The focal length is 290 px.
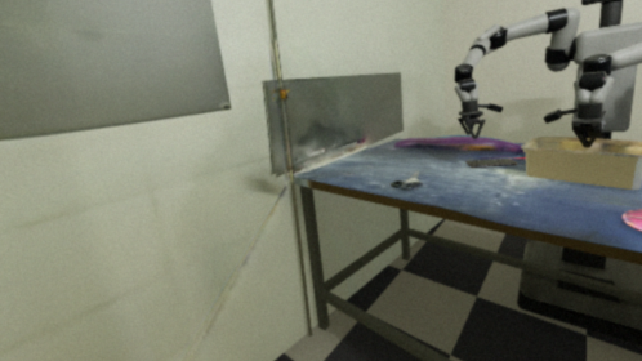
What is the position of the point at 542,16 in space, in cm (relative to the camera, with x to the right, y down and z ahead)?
(102.8, -68.7, 105.6)

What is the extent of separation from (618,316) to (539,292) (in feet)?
0.838

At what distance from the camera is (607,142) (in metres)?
0.829

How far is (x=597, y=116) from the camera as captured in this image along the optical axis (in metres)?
0.774

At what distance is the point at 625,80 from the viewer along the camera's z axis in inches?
38.91

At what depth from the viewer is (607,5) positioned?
0.960 m

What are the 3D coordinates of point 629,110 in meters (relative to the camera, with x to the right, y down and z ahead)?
(1.323, -0.283, 1.013)

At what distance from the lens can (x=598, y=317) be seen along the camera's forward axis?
1203 mm

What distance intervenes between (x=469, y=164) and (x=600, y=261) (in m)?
0.937

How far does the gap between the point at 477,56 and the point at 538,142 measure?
414 millimetres

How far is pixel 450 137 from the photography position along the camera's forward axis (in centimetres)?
134.1

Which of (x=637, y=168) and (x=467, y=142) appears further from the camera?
(x=467, y=142)

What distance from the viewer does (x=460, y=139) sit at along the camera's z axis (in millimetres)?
1289

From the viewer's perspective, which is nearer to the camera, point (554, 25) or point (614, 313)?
point (554, 25)

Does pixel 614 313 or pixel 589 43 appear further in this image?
pixel 614 313

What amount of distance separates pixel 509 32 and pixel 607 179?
72.3cm

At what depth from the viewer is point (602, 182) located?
760mm
